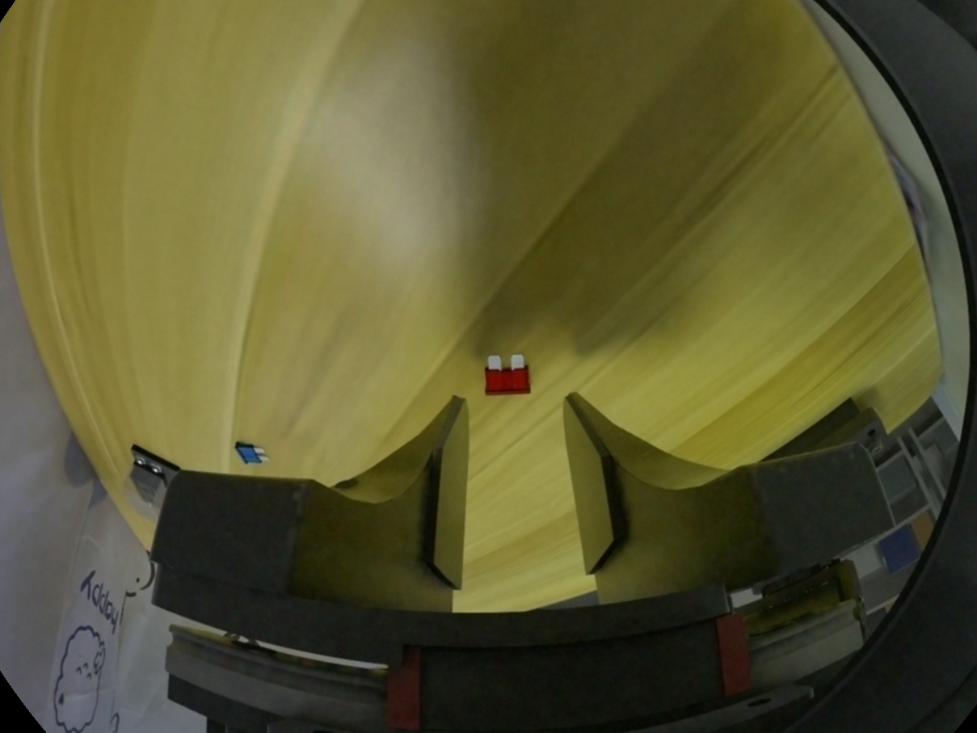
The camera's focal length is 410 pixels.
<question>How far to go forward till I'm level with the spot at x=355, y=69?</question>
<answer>0.038 metres</answer>
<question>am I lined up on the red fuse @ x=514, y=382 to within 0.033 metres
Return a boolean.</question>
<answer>true</answer>
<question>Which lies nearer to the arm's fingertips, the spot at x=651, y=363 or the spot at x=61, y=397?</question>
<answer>the spot at x=651, y=363</answer>
